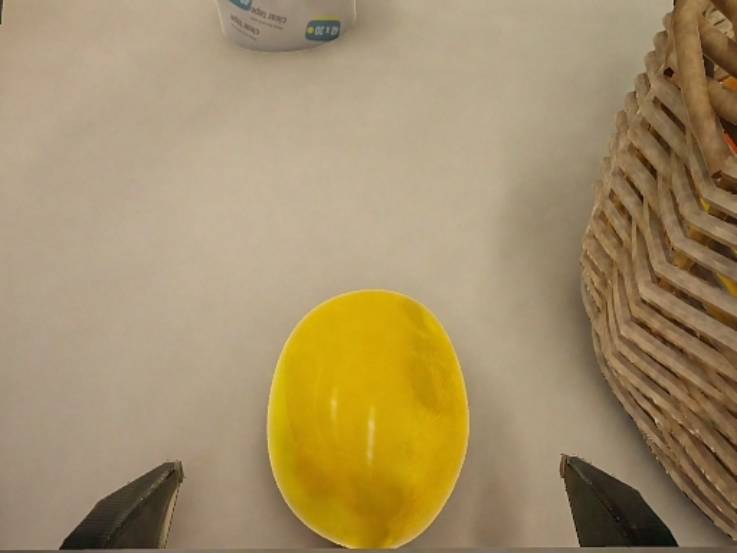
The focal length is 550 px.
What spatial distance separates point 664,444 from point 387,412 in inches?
3.41

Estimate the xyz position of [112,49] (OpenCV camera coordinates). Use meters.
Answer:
(-0.159, -0.141, 0.343)

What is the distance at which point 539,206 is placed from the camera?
0.766ft

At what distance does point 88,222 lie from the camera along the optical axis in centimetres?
23.7

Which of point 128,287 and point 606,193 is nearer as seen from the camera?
point 606,193

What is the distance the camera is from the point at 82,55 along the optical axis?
33.9 centimetres

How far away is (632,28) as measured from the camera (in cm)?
33.6

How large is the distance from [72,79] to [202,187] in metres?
0.14

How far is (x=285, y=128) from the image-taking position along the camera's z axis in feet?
0.91

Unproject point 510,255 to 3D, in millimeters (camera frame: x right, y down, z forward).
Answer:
(55, -8, 216)

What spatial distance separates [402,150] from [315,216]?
0.06 m

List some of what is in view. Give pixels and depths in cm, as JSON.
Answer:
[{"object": "yellow fruit", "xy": [333, 432], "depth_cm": 11.6}]

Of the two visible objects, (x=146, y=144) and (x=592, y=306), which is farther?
(x=146, y=144)

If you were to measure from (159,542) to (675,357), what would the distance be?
121 mm

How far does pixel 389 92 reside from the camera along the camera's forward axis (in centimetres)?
29.8

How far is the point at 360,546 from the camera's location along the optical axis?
0.389 ft

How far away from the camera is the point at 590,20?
344 millimetres

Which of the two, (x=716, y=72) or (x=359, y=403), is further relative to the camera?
(x=716, y=72)
